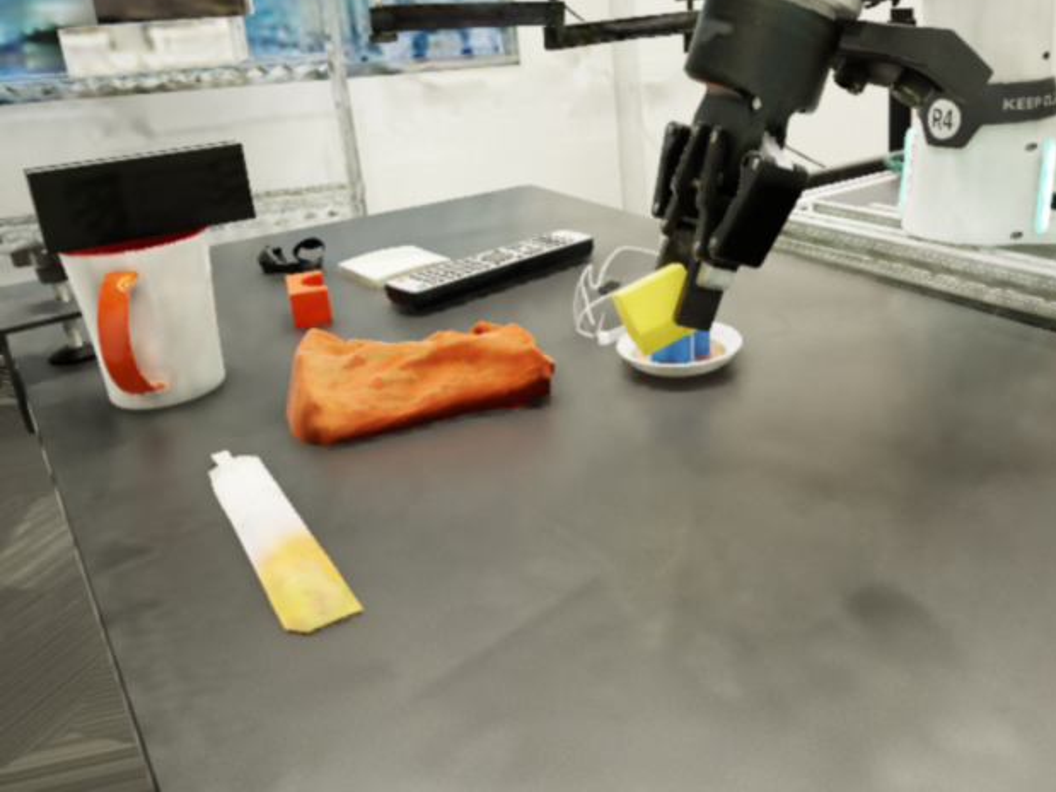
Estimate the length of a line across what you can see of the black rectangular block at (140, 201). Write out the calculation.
Real span ≈ 5.4 cm
Endpoints: (132, 153), (147, 236)
Apparent span = √((147 − 132)² + (236 − 153)²) = 84 px
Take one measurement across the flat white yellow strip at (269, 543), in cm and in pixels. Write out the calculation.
Real span ≈ 3.2 cm
Endpoints: (249, 557), (301, 522)
Apparent span = √((301 − 249)² + (557 − 522)²) = 63 px
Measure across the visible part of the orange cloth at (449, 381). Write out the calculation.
Real span ≈ 16.3 cm
Endpoints: (290, 388), (550, 378)
Apparent span = √((550 − 290)² + (388 − 378)²) = 260 px
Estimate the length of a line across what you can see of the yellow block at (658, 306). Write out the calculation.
Real span ≈ 4.0 cm
Endpoints: (644, 278), (676, 341)
Apparent span = √((676 − 644)² + (341 − 278)²) = 71 px
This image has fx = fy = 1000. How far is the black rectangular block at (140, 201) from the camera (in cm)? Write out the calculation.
Distance = focal length × real span ÷ apparent span = 1000 × 5.4 ÷ 84 = 64.3 cm
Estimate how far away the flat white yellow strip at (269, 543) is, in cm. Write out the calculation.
Distance = focal length × real span ÷ apparent span = 1000 × 3.2 ÷ 63 = 50.8 cm
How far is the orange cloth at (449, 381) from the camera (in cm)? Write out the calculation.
Distance = focal length × real span ÷ apparent span = 1000 × 16.3 ÷ 260 = 62.7 cm
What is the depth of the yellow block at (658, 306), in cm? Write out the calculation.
Distance = focal length × real span ÷ apparent span = 1000 × 4.0 ÷ 71 = 56.3 cm
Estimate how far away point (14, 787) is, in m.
1.48
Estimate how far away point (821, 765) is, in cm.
34.3
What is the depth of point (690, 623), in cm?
42.0
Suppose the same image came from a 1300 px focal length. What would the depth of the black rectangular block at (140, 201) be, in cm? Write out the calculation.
Distance = focal length × real span ÷ apparent span = 1300 × 5.4 ÷ 84 = 83.6 cm
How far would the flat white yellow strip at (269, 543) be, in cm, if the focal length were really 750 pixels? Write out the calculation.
Distance = focal length × real span ÷ apparent span = 750 × 3.2 ÷ 63 = 38.1 cm
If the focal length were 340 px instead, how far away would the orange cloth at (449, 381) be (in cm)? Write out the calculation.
Distance = focal length × real span ÷ apparent span = 340 × 16.3 ÷ 260 = 21.3 cm
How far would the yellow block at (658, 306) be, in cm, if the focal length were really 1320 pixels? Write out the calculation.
Distance = focal length × real span ÷ apparent span = 1320 × 4.0 ÷ 71 = 74.4 cm
